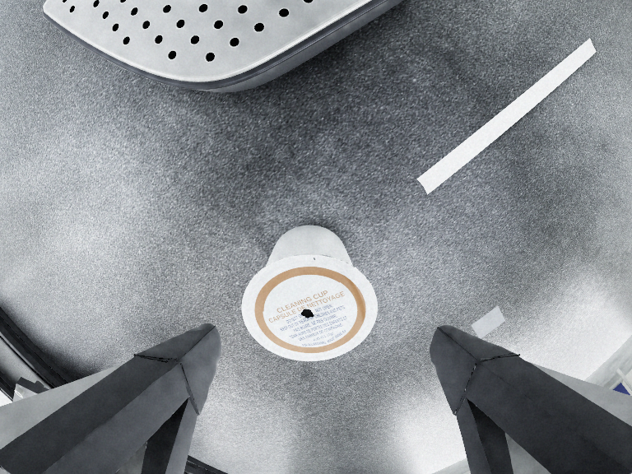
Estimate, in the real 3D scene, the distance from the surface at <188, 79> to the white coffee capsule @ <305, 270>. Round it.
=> Approximately 3in.
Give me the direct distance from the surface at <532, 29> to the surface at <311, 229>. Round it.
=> Approximately 6in.
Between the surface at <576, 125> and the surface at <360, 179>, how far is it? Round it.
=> Approximately 5in.
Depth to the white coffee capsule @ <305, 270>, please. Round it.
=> Maybe 4in.
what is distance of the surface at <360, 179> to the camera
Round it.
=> About 5in from the camera.
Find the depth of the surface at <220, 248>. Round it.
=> I'd estimate 6in.
